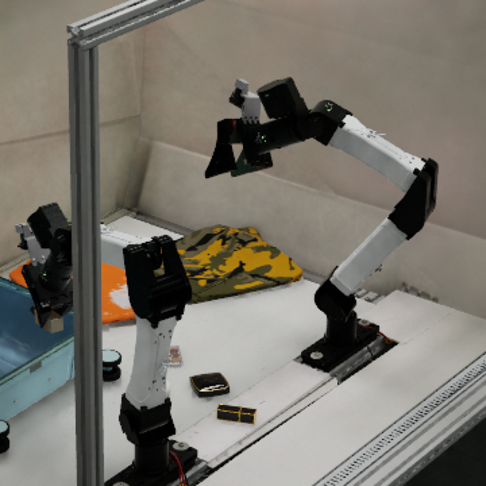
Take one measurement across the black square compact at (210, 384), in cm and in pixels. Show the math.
Physical span ≈ 7.4 cm
Edges: (191, 387), (228, 382)
Span in the image = √((228 - 191)² + (387 - 382)²) = 37 px
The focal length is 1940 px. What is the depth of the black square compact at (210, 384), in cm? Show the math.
Depth = focal length × physical span / span in the image = 1940 × 7.4 / 37 = 388.0 cm
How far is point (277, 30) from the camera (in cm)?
426.0
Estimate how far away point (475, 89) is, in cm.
400.2
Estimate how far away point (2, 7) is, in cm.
407.7
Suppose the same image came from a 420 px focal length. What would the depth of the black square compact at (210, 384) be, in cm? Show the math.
Depth = focal length × physical span / span in the image = 420 × 7.4 / 37 = 84.0 cm
